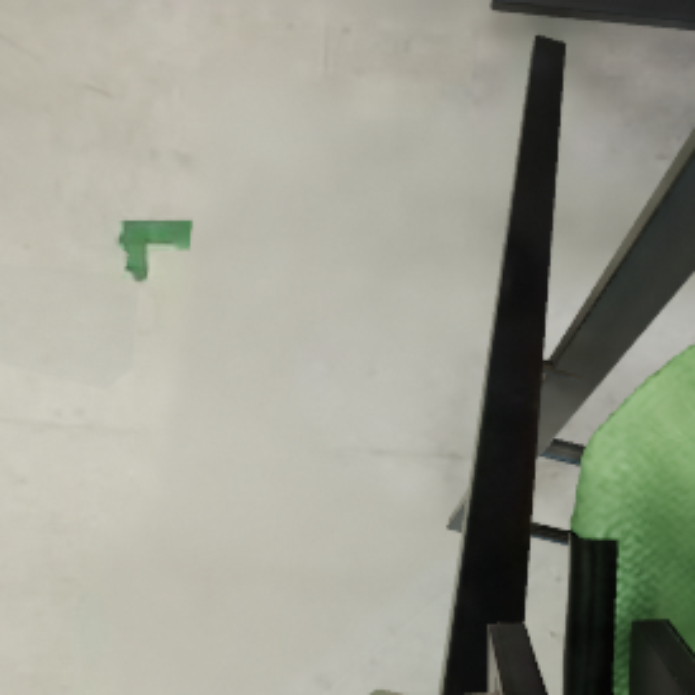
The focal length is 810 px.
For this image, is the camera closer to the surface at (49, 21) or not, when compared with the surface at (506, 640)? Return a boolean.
False
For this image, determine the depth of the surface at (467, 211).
86.4 centimetres.
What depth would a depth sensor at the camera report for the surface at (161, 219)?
88.9 centimetres.
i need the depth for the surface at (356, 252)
87.4 centimetres.
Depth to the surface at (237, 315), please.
88.7 centimetres.
